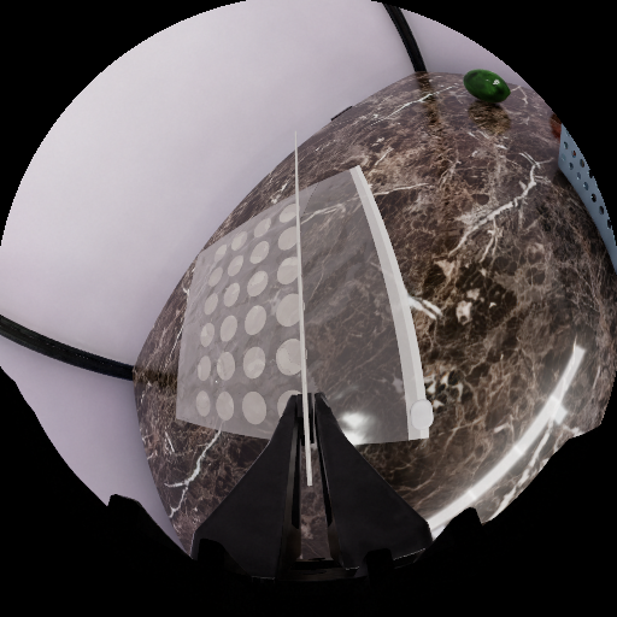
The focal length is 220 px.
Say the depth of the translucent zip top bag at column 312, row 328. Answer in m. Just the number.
0.169
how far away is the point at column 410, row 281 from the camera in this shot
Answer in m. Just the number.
0.148
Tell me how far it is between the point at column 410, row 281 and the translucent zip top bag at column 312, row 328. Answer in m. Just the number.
0.083
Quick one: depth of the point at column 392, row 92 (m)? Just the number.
0.275
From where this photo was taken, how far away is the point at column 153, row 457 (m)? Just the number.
0.245
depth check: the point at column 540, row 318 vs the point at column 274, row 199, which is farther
point at column 274, row 199
